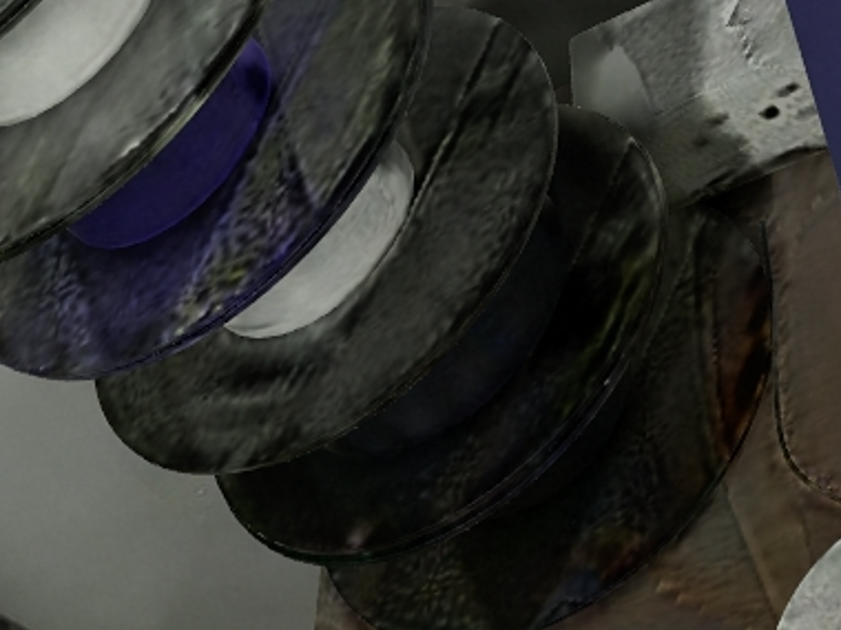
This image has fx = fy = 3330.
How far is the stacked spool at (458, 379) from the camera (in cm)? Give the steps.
Real size ≈ 18.6 cm
Edges: (300, 552), (652, 168)
Size in pixels = sqrt((652 - 300)^2 + (552 - 168)^2) = 521 px
Depth = focal length * real size / size in pixels = 3330 * 18.6 / 521 = 118.9 cm
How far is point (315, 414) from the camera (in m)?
1.130
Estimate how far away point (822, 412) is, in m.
1.167
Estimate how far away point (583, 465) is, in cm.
122.5
